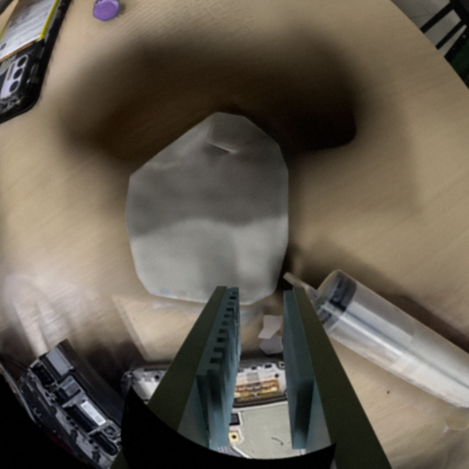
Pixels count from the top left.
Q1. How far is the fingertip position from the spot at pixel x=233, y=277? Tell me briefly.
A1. 0.019 metres from the fingertips.

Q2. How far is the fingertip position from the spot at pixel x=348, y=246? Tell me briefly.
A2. 0.046 metres from the fingertips.

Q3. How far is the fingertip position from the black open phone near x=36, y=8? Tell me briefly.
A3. 0.269 metres from the fingertips.

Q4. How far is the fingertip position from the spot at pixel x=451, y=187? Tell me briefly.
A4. 0.105 metres from the fingertips.

